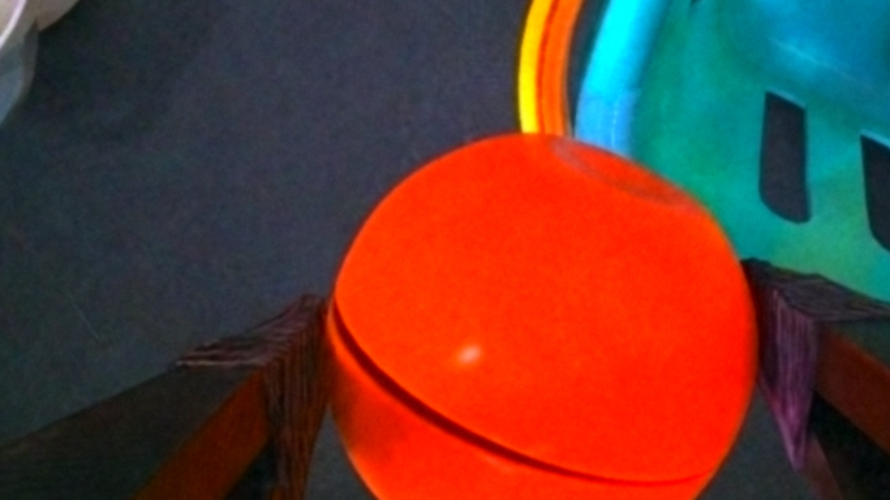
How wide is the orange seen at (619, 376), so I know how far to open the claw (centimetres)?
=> 5.2
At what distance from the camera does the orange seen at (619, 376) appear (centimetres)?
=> 11.2
